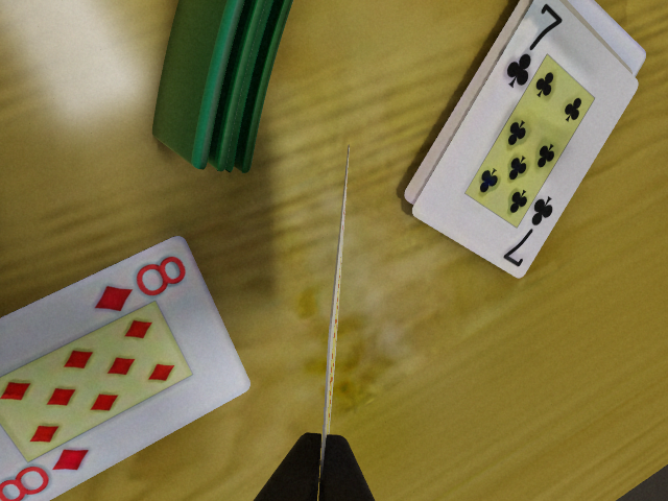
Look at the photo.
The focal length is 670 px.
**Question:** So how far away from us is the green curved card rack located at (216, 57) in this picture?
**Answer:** 6.0 inches or so.

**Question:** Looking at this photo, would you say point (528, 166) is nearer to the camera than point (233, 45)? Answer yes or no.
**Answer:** no

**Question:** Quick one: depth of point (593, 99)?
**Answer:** The camera is 9.7 inches from point (593, 99).

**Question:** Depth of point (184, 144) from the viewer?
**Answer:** Somewhere near 6.5 inches.

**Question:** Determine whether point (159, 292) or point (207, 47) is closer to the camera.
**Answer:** Pretty sure it's point (207, 47).

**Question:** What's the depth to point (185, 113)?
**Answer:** It's about 6.5 inches away.

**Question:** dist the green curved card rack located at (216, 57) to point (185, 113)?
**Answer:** It comes to 0.8 inches.

